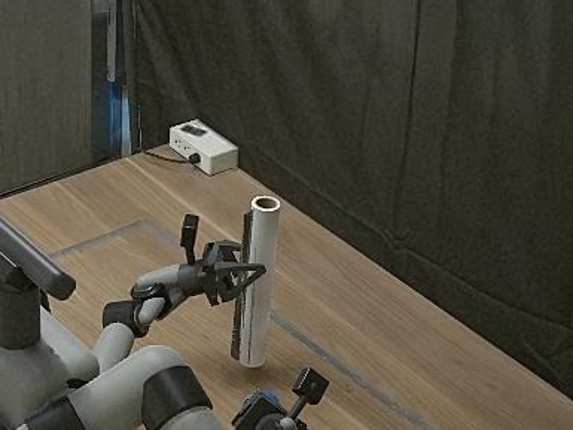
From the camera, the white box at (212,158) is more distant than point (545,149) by 2.0 feet.
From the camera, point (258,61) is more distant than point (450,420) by 1.5 feet.
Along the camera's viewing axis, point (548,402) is 9.4 feet out.
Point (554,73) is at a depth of 9.0 feet.
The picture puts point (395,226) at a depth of 10.1 feet.
